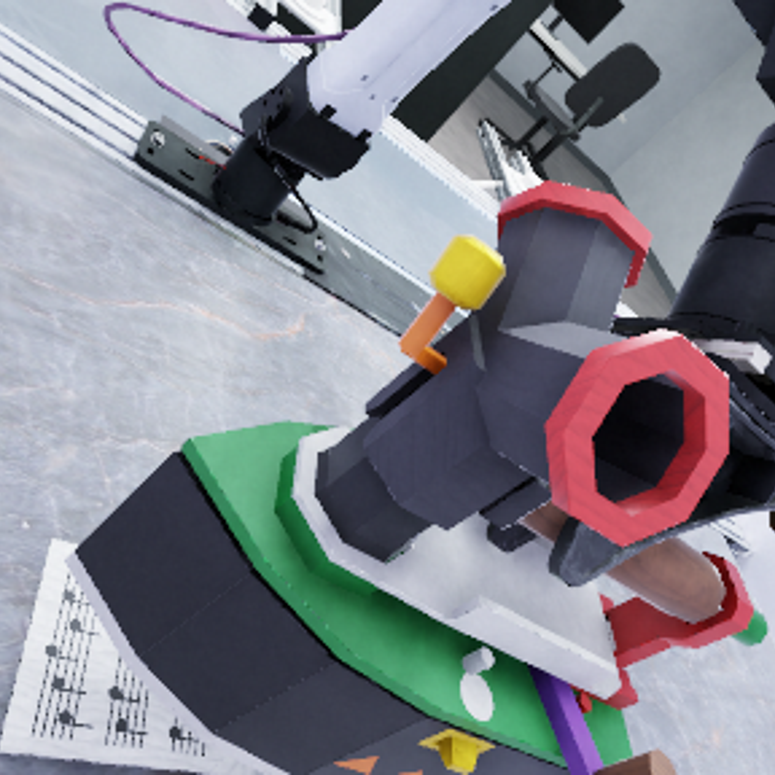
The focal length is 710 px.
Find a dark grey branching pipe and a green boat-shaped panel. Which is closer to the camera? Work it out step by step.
Dark grey branching pipe: at (483, 421), depth ≈ 19.4 cm
Green boat-shaped panel: at (421, 649), depth ≈ 24.7 cm
Compare the depths: 19.4 < 24.7
Answer: dark grey branching pipe
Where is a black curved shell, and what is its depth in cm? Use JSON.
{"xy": [157, 614], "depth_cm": 24.9}
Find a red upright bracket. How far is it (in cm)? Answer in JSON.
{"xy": [639, 633], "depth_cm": 30.6}
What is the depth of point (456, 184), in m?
1.212
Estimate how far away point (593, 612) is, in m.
0.318
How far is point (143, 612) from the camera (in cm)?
25.2
